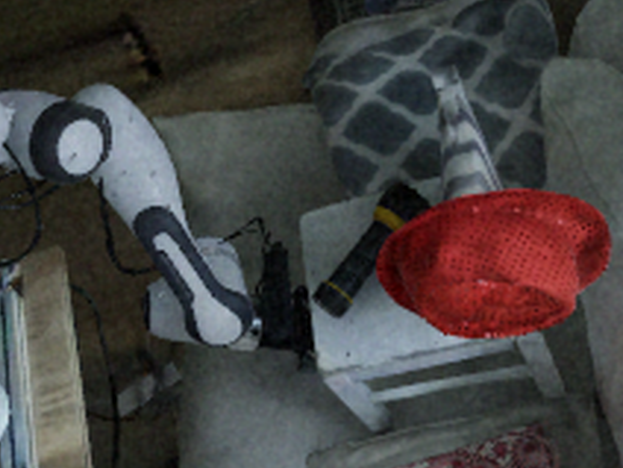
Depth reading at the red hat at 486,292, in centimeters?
133 cm
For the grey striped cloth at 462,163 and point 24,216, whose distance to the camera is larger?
point 24,216
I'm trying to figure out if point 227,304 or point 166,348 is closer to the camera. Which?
point 227,304
